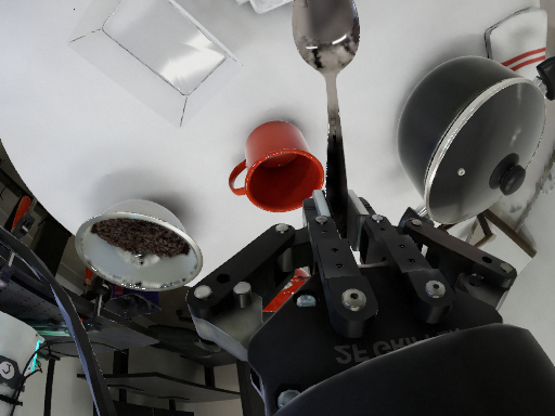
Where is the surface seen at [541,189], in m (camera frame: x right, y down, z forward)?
(1.230, -0.088, 0.878)

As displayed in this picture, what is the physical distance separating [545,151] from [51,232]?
5.724 ft

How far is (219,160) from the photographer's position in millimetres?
369

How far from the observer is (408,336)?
6.6cm

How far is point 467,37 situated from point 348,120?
22.3 cm

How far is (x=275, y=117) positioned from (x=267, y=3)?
0.474ft

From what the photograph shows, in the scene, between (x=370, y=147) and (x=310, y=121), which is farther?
(x=370, y=147)

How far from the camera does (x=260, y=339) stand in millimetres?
69

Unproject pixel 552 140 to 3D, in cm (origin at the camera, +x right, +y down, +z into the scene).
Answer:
(116.5, -28.7, 74.1)

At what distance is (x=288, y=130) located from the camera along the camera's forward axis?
0.319m

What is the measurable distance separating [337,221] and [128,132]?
0.959 feet

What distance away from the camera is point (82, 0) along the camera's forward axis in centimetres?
18.2

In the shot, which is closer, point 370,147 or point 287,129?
point 287,129

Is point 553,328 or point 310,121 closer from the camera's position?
point 310,121

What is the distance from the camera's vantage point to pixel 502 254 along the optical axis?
1182 mm

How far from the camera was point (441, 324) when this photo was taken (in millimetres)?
68

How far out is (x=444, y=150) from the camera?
0.835 ft
